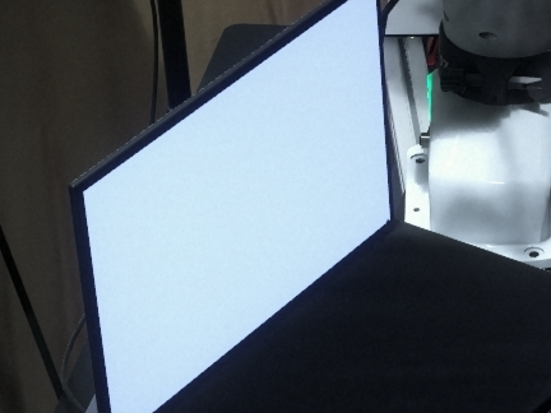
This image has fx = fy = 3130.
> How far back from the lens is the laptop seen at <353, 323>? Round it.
8 feet
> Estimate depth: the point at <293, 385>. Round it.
8 feet
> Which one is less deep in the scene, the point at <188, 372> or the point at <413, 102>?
the point at <188, 372>
